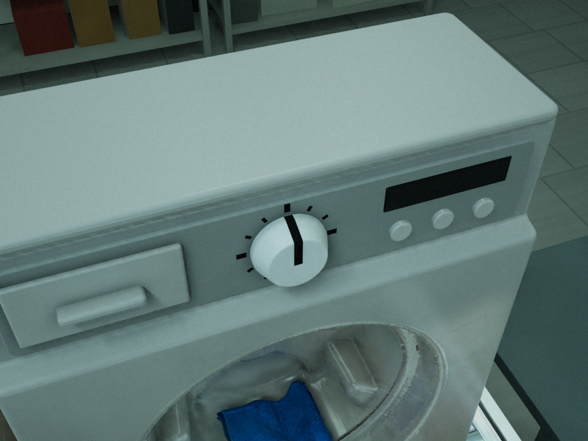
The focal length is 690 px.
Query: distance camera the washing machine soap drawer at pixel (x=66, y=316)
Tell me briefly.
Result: Roughly 15.0 inches.
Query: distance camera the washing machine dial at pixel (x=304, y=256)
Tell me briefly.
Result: Roughly 16.2 inches.
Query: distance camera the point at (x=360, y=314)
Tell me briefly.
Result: Roughly 18.9 inches.
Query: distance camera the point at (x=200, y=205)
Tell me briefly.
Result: Roughly 15.1 inches.
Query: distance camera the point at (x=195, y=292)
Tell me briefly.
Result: Roughly 16.8 inches.
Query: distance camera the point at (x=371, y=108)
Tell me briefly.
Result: Roughly 17.3 inches.
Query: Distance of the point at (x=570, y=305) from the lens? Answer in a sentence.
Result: It's 43.6 inches away.
